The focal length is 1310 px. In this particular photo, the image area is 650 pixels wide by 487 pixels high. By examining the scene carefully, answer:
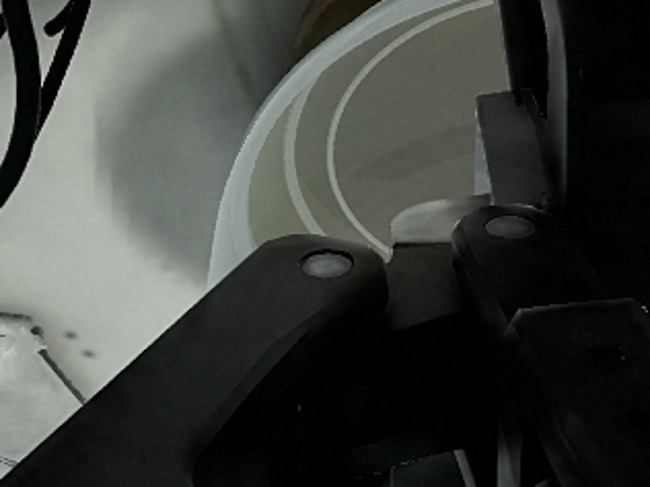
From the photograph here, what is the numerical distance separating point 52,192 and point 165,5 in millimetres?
63

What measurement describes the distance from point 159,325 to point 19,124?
0.170 meters

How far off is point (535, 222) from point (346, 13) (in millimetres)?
140

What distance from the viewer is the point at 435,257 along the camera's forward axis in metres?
0.135

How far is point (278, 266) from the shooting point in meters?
0.124

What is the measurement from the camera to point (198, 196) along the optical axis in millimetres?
313

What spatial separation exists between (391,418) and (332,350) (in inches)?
0.46

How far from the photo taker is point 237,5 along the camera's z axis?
10.70 inches

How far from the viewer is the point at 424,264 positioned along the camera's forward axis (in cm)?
13.4

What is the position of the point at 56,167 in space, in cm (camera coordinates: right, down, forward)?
(-6.2, -1.8, 30.7)

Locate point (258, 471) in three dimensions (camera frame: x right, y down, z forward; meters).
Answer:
(-0.006, 0.019, 0.111)

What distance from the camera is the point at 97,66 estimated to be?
0.284 metres

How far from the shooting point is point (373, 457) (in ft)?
0.416

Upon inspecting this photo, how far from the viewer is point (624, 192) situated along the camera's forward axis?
132mm

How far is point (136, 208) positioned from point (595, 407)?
0.233 metres

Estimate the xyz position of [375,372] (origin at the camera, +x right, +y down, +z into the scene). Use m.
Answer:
(0.005, 0.012, 0.123)

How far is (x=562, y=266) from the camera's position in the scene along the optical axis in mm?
121
